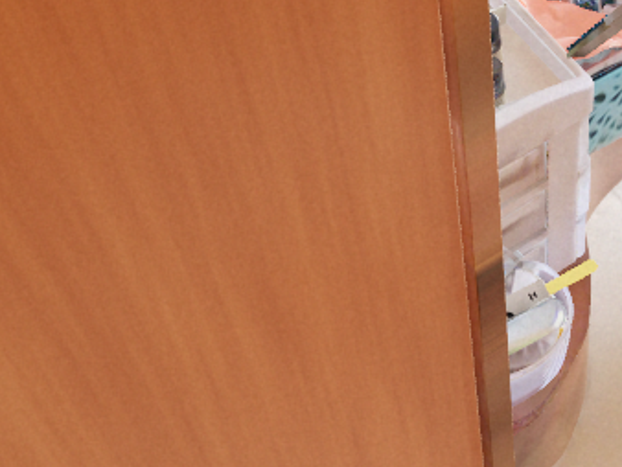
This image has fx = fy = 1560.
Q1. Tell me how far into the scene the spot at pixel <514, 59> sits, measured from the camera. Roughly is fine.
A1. 1.2 m

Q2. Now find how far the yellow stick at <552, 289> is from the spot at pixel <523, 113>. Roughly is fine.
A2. 0.2 m

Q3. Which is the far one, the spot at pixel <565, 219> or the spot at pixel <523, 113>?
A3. The spot at pixel <565, 219>

